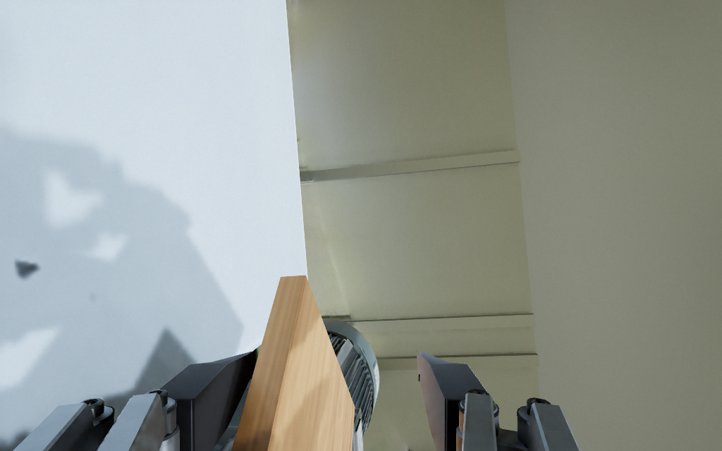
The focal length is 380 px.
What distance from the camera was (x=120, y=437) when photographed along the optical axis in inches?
2.61

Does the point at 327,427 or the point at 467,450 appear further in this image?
the point at 327,427

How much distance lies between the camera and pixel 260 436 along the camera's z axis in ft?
0.371

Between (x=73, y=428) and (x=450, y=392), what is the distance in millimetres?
84

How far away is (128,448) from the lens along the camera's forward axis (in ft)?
0.207

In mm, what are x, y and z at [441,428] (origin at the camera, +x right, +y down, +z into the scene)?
(22, 55, 103)

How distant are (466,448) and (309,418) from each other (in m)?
0.103

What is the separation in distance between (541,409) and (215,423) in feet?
0.294

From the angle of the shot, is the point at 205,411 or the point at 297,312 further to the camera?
the point at 297,312

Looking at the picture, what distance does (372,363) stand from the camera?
2.361 feet

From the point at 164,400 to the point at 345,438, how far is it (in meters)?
0.145

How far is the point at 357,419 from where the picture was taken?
0.389 m

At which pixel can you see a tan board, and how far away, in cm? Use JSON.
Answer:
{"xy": [306, 413], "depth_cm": 14.6}

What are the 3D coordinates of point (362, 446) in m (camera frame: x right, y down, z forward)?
(0.002, 0.228, 0.394)

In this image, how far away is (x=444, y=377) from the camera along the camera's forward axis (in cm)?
11.3

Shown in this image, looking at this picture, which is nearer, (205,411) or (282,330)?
(205,411)

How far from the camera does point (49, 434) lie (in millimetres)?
67

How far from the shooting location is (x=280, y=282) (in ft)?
0.521
